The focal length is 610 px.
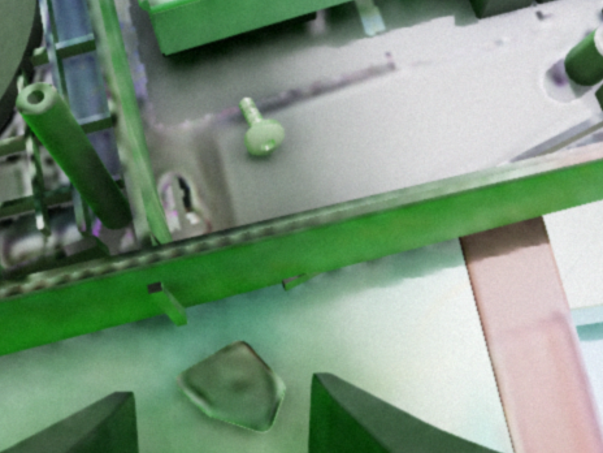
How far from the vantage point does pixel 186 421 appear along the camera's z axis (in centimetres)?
10.7

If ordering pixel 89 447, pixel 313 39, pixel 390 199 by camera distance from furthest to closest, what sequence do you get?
pixel 313 39, pixel 390 199, pixel 89 447

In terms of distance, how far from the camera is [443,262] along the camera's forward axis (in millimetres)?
118

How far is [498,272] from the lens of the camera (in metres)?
0.117

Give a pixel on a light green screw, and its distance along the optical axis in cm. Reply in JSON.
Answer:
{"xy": [259, 143], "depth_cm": 11.4}

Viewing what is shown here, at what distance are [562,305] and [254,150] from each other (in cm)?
6.3

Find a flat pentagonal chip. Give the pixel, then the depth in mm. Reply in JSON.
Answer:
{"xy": [237, 389], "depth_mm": 105}

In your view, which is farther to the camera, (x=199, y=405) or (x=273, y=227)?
(x=199, y=405)

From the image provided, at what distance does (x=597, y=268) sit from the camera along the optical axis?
0.727m

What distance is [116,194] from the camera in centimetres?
10.5

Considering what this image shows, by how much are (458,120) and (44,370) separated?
0.301ft

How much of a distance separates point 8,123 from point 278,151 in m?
0.055

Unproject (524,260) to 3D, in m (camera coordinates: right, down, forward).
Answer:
(0.041, 0.007, 0.118)

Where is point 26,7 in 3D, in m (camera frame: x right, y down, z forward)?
(-0.056, -0.045, 0.124)

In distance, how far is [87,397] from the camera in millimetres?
108

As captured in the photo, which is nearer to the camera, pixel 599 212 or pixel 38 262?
pixel 38 262

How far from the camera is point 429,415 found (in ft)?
0.356

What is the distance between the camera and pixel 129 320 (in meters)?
0.107

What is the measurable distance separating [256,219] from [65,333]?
0.040m
